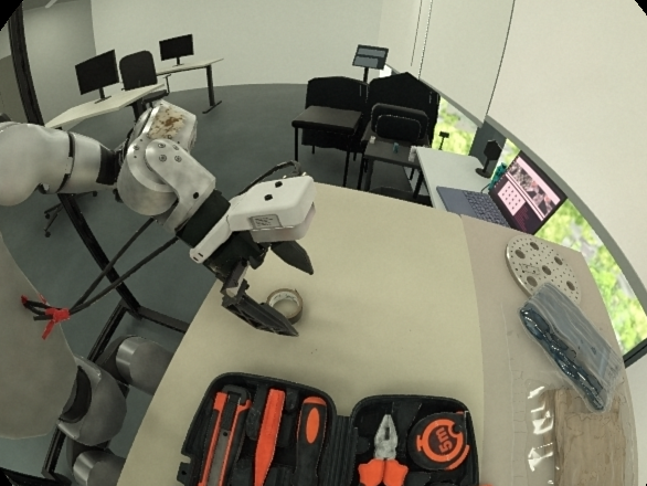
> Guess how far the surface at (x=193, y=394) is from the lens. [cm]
Approx. 25.3 centimetres.
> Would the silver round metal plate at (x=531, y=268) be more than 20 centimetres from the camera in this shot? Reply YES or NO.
YES.
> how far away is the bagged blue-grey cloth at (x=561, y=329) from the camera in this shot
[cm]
Approx. 28.2 centimetres.
